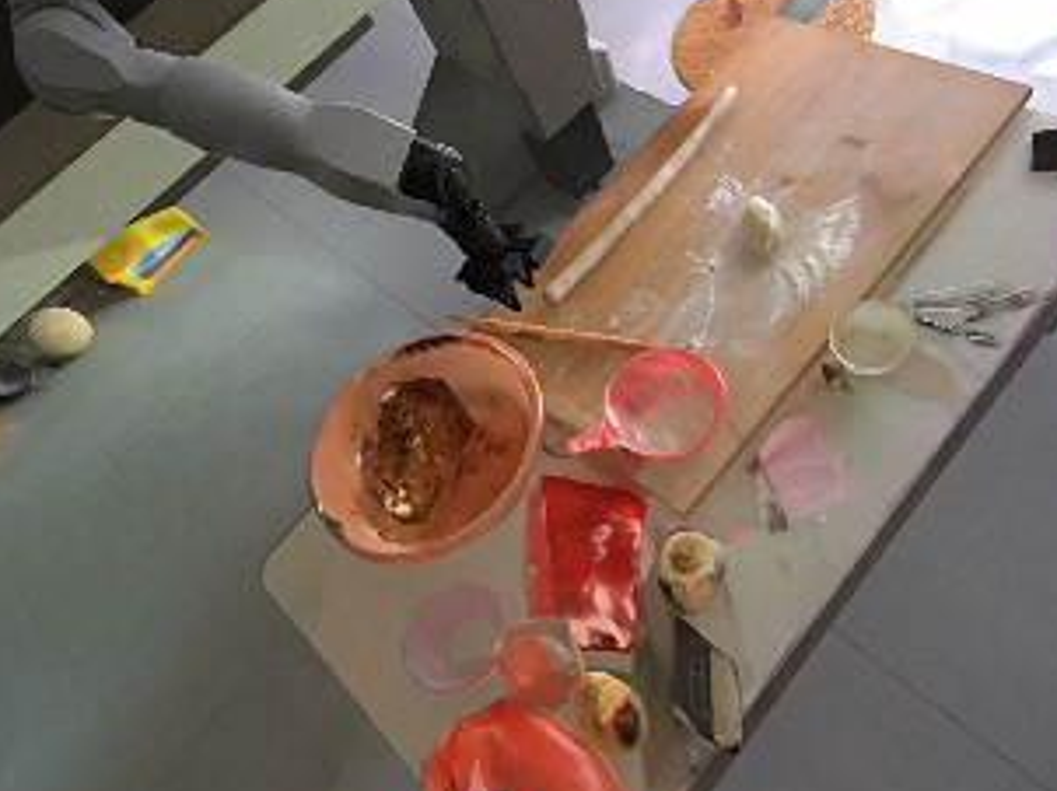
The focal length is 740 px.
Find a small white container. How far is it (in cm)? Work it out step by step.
Position in the image: (866, 323)
Opposite edges: (873, 301), (873, 373)
Span in pixels = 373 − 301 = 72 px
True span ≈ 9.9 cm
Distance from the camera = focal length × true span / span in pixels = 740 × 9.9 / 72 = 101.8 cm
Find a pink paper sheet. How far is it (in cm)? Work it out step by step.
Position in the image: (782, 460)
Opposite edges: (752, 482), (825, 446)
Span in pixels = √((825 − 752)² + (482 − 446)²) = 81 px
True span ≈ 10.6 cm
Distance from the camera = focal length × true span / span in pixels = 740 × 10.6 / 81 = 96.8 cm
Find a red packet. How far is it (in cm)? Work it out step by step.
Position in the image: (575, 523)
Opposite edges: (550, 562), (640, 568)
Span in pixels = √((640 − 550)² + (568 − 562)²) = 90 px
True span ≈ 12.2 cm
Distance from the camera = focal length × true span / span in pixels = 740 × 12.2 / 90 = 100.3 cm
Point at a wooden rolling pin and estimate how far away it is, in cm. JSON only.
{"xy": [554, 337], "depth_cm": 112.6}
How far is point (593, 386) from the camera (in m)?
1.089
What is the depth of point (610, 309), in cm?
114.7
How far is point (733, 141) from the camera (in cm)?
124.2
